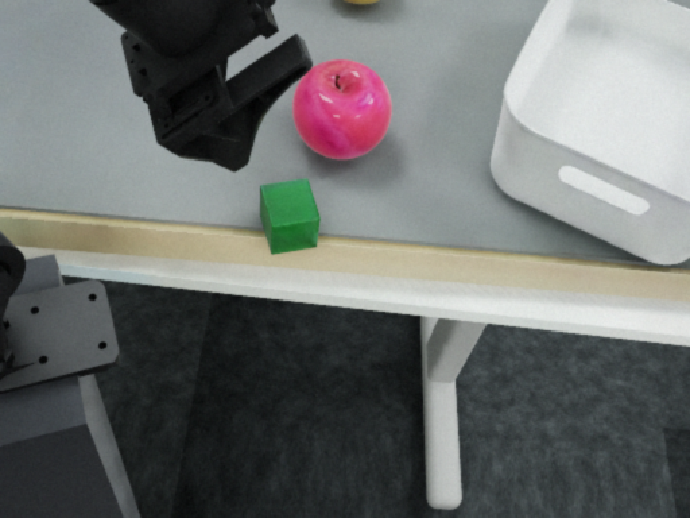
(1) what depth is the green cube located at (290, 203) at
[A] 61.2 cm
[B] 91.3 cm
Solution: [A] 61.2 cm
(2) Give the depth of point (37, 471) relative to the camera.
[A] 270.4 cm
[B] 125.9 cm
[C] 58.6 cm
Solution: [C] 58.6 cm
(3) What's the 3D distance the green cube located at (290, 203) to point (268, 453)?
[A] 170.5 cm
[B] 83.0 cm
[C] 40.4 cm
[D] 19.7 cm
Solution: [B] 83.0 cm
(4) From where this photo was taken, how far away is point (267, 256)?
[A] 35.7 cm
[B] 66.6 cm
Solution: [B] 66.6 cm
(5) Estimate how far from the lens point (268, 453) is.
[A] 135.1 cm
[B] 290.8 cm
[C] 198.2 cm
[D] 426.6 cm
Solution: [A] 135.1 cm
